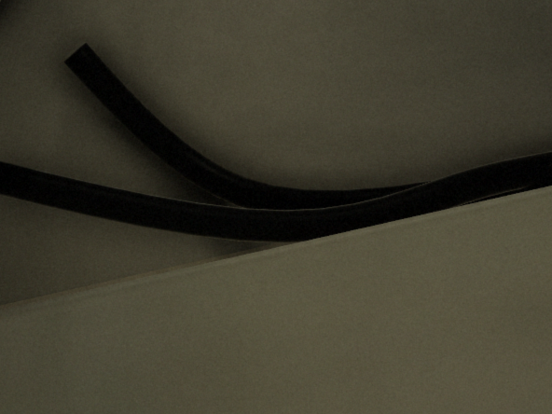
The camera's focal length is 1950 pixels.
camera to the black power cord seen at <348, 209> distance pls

It's about 31.7 cm away.

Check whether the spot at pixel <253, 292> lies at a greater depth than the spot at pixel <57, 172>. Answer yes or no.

no

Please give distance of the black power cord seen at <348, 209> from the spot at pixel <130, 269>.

They're about 5.0 cm apart.

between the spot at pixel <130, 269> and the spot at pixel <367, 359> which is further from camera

That would be the spot at pixel <130, 269>.

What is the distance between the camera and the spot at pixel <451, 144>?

35.2 cm, roughly.

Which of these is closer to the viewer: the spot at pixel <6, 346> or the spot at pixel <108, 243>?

Going with the spot at pixel <6, 346>.

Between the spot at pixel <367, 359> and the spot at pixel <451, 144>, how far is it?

Looks like 11.2 cm.

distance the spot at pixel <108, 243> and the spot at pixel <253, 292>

I'd say 10.5 cm.

